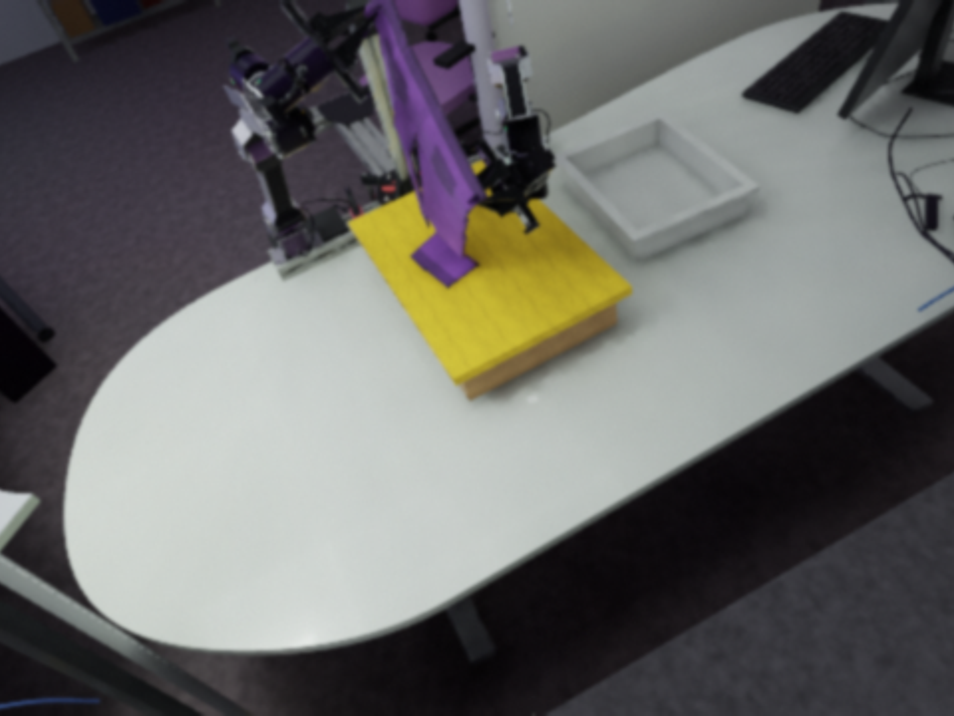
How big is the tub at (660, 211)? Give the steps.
Actual size: about 29.4 cm
Edge pixels: (588, 211), (720, 155)
Apparent size = sqrt((720 - 588)^2 + (211 - 155)^2) = 143 px
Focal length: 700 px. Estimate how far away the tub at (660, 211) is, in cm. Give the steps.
Depth = focal length * actual size / apparent size = 700 * 29.4 / 143 = 143.9 cm
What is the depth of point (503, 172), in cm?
108.6
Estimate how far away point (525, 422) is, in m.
1.225
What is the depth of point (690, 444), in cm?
113.7
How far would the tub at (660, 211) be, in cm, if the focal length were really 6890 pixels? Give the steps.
Depth = focal length * actual size / apparent size = 6890 * 29.4 / 143 = 1416.5 cm
